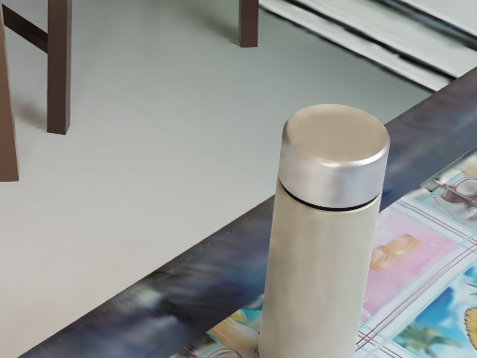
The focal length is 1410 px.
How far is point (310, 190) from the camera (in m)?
0.84
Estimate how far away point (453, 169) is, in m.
1.14
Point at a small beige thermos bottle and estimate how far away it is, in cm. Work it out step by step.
Pixel: (313, 329)
Edge pixels: (266, 276), (365, 290)
Span in the image = √((365 - 266)² + (290 - 276)²) = 100 px
True span ≈ 6.4 cm
Depth = focal length · true span / span in the image = 1410 · 6.4 / 100 = 90.2 cm
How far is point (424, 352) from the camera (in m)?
0.97
